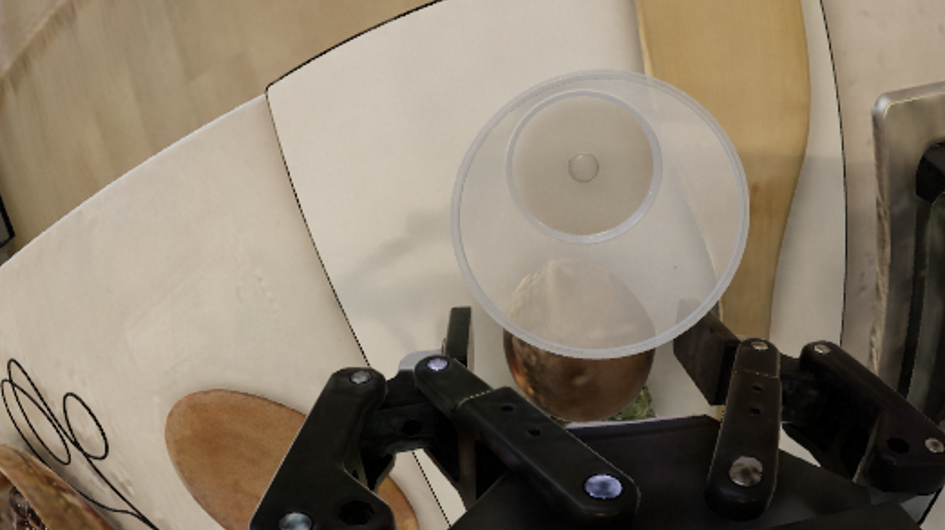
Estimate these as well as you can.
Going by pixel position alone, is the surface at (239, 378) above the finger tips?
no

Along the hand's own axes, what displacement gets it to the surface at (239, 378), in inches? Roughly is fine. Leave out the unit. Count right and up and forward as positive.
-7, -3, 2

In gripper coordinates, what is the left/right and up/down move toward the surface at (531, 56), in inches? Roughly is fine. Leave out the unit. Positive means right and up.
-1, 4

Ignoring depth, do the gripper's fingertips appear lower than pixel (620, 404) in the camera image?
no

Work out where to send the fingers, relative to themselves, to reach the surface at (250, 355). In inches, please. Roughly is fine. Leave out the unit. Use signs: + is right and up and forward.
-6, -2, 2

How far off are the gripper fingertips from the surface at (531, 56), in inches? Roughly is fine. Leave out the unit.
4

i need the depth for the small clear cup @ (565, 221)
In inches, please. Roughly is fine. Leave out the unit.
7

